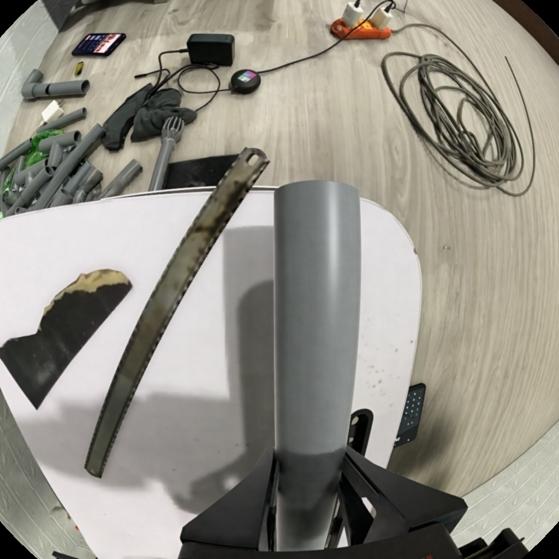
Prompt: If you measured straight from the hacksaw blade at pixel [116, 413] to the pipe offcut at pixel [50, 125] with a ruler, what would you get? [centimetres]
Response: Around 57.4 cm

Prompt: I need the actual distance from the black irregular scrap at pixel [34, 367] to the long grey pvc pipe at pixel [314, 276], not the on-screen one. [centimetres]
Response: Around 22.7 cm

Prompt: Looking at this photo, is the long grey pvc pipe at pixel [314, 276] farther from the camera than the surface at [169, 264]? Answer yes or no.
Response: No

